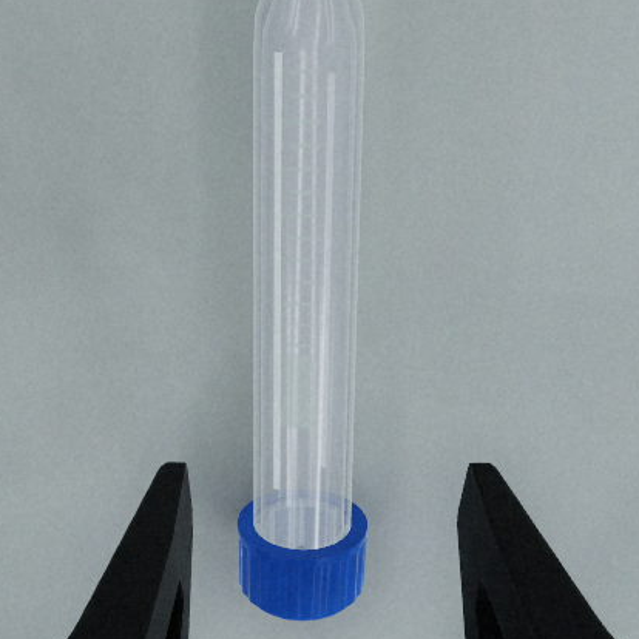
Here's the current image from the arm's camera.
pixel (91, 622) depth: 0.096 m
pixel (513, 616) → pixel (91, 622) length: 0.045 m
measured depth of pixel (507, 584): 0.107 m
